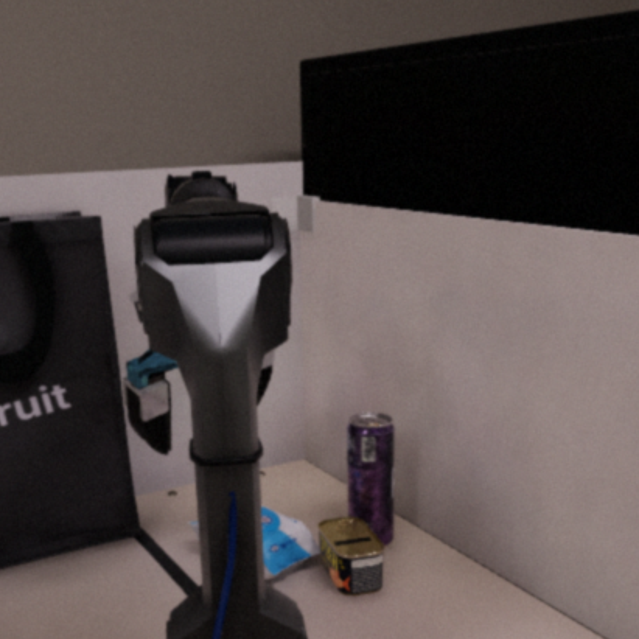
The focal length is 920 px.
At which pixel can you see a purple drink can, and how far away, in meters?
(370, 448), 1.066 meters

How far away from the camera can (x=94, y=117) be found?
6.574ft

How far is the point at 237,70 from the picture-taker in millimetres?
2160

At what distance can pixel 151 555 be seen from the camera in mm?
1081

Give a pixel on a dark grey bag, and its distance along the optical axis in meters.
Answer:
(14, 414), 1.045 meters

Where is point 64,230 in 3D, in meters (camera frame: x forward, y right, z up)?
(1.031, -0.288, 0.098)

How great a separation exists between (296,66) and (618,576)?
64.41 inches

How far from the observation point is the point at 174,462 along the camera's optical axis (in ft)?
4.23

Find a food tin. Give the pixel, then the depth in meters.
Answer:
(344,538), 1.017 meters

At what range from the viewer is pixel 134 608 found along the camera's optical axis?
0.96 meters

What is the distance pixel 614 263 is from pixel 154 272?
1.518 feet

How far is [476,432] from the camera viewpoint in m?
1.04

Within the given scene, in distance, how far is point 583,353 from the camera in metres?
0.89

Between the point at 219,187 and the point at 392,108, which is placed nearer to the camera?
the point at 219,187

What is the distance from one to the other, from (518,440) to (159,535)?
0.47 meters

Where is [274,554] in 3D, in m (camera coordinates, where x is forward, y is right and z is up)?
(1.012, -0.052, -0.264)

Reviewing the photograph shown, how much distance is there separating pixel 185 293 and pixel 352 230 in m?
0.68

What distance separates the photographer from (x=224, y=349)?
54.7 centimetres
